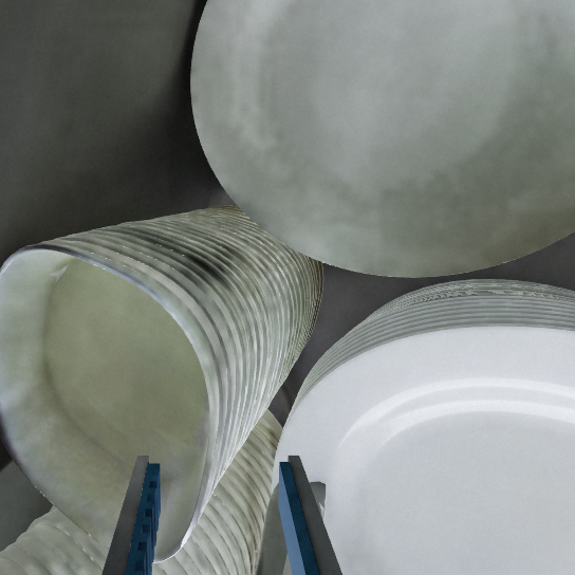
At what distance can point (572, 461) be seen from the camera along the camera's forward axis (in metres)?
0.21

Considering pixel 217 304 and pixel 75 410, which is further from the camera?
pixel 75 410

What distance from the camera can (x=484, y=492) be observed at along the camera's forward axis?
229 mm

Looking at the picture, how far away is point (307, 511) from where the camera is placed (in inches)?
4.51

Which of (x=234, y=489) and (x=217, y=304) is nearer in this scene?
(x=217, y=304)

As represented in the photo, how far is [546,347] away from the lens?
0.18 meters

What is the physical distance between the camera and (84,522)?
0.19 metres

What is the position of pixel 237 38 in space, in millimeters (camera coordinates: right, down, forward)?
(-34, -175, 199)

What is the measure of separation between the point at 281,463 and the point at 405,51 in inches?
8.63

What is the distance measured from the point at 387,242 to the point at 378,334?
56 millimetres

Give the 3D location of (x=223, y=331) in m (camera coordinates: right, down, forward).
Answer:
(-0.030, 0.014, 0.152)

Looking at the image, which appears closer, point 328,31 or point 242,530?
point 328,31

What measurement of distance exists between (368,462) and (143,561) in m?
0.16

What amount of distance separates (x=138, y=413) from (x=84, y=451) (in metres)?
0.05

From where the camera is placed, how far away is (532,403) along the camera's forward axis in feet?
0.66

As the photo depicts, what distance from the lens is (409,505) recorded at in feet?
0.80

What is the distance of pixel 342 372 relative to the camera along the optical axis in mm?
205

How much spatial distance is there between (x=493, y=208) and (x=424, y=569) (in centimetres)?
19.6

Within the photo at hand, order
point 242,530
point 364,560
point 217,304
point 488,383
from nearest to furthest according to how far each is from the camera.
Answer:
point 217,304
point 488,383
point 364,560
point 242,530

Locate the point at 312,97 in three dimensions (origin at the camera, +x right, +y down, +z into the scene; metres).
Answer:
(0.015, -0.132, 0.215)

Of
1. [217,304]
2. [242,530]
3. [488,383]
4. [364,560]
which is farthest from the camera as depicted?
[242,530]

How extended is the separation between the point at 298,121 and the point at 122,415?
0.689ft

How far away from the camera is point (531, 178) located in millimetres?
201
